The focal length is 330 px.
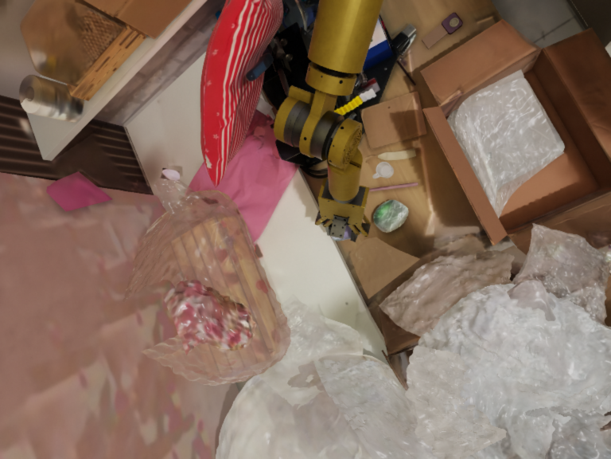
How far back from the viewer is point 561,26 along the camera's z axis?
1.250 metres

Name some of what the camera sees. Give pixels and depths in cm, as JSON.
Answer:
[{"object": "cellophane wrapped package", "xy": [237, 302], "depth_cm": 79.4}, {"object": "cream strip", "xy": [406, 154], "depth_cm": 78.6}, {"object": "crumpled plastic wrap sheet", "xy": [434, 370], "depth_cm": 54.1}]

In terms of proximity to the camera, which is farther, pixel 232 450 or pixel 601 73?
pixel 232 450

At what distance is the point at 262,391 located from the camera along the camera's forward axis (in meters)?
0.810

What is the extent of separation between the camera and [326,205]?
604mm

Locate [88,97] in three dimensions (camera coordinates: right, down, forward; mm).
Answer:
(-486, -295, 749)

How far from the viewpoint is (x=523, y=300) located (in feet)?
1.566

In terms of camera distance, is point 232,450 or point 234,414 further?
point 234,414

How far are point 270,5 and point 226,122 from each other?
22.7cm

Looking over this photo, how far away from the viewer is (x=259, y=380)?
33.15 inches

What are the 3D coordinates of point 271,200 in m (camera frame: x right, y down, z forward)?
(-0.092, -0.079, 0.906)

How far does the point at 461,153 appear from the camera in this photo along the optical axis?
2.084ft

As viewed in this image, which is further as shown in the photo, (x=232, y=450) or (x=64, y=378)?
(x=232, y=450)

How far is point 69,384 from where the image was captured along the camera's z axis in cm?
64.2

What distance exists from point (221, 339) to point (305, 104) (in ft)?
1.697

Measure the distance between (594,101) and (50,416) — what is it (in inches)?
43.27

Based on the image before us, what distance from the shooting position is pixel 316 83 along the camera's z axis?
0.387 meters

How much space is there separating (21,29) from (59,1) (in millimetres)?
135
